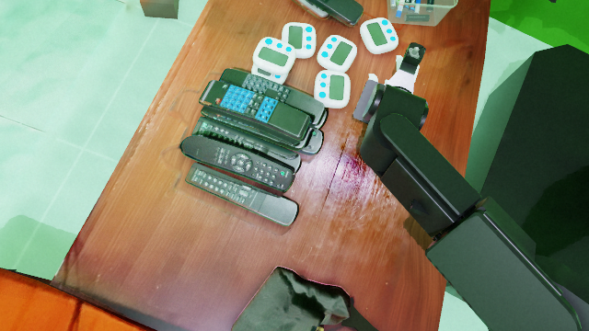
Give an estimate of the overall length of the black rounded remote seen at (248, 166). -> 0.197 metres
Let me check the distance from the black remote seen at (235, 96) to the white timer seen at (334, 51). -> 0.224 metres
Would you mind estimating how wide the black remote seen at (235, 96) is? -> 0.051 metres
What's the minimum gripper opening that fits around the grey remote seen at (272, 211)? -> 0.041 metres
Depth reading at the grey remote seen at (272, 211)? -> 0.712 metres
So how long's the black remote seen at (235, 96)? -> 0.194 metres
